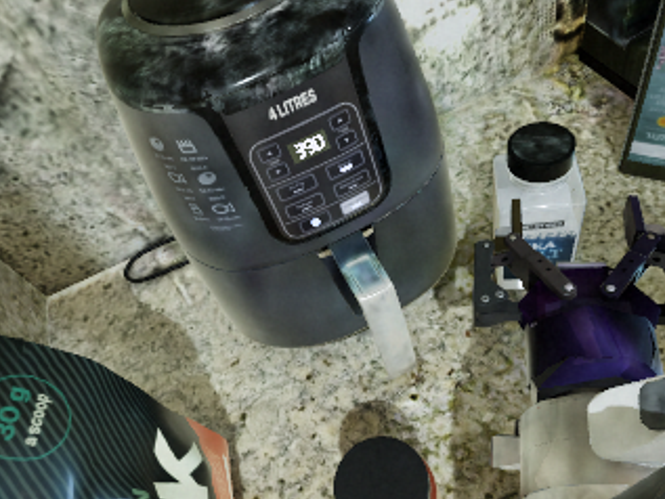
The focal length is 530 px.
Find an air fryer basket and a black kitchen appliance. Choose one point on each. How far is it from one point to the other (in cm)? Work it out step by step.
Air fryer basket: at (366, 292), depth ~ 39.6 cm
Black kitchen appliance: at (273, 42), depth ~ 32.0 cm
Difference in the image plane ~ 16.3 cm
Depth difference = 39.6 - 32.0 = 7.6 cm
Straight-line distance = sqrt(difference in the image plane**2 + depth difference**2) = sqrt(16.3**2 + 7.6**2) = 18.0 cm
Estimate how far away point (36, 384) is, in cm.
31.5
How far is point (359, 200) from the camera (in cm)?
39.2
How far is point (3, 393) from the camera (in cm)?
30.0
